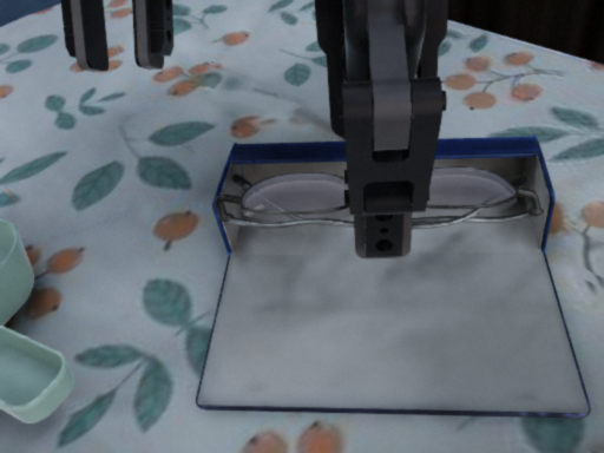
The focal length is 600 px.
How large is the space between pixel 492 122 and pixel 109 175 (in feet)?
0.80

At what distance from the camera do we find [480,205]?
0.773ft

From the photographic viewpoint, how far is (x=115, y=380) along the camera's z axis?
0.878 ft

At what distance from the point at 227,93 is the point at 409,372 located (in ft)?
0.86

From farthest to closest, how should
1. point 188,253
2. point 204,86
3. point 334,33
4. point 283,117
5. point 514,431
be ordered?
point 204,86, point 283,117, point 188,253, point 514,431, point 334,33

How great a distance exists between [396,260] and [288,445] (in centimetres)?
10.7

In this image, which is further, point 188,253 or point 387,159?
point 188,253

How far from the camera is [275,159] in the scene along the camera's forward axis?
0.31 metres

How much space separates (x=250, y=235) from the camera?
0.32 m

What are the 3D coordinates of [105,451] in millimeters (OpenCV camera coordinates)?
(-80, 91, 243)

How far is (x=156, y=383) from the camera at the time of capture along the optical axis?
26.4cm

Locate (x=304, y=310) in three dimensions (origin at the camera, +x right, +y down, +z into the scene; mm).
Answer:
(1, 40, 282)

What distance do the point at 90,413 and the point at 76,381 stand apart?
0.02m

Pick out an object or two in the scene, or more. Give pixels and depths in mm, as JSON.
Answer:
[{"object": "eyeglasses", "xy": [282, 191], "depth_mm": 262}]

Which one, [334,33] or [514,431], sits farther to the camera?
[514,431]

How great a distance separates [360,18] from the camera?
0.16 metres

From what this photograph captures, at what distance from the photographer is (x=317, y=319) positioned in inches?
10.95

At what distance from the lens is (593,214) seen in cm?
31.3
